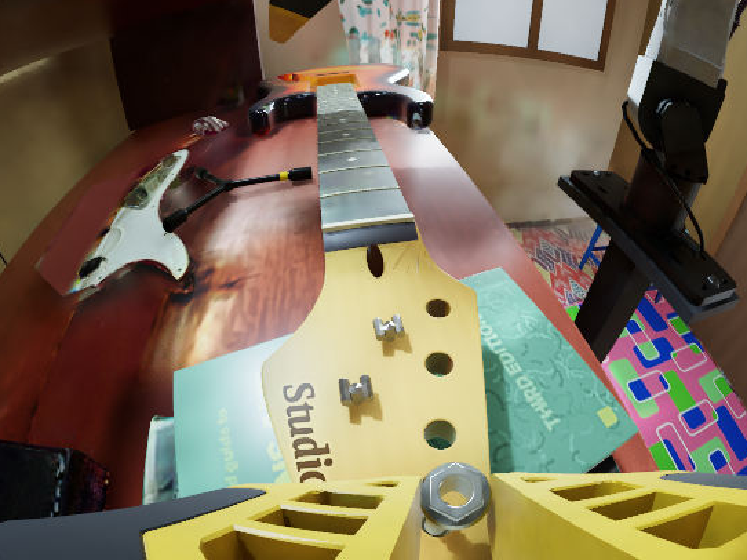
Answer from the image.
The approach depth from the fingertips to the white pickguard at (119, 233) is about 18.8 centimetres.
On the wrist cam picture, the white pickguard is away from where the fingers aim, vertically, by 9.4 centimetres up.
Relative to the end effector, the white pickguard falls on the left.
